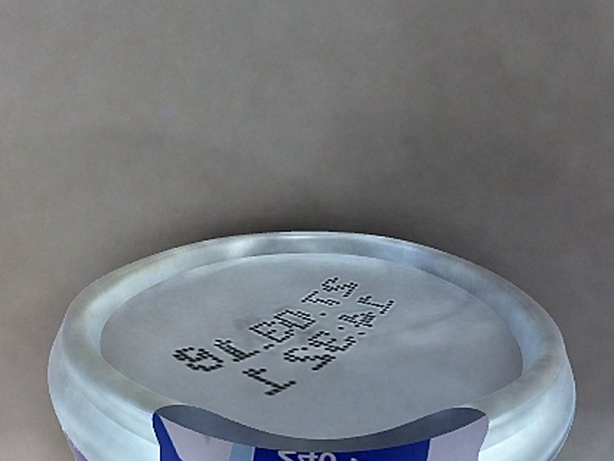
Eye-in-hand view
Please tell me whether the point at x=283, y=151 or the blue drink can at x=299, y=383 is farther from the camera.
point at x=283, y=151

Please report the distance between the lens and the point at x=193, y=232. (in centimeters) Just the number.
6.6

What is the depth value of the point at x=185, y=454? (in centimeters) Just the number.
5.5

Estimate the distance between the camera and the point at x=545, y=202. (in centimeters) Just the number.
6.9

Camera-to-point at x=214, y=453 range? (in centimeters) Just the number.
6.2

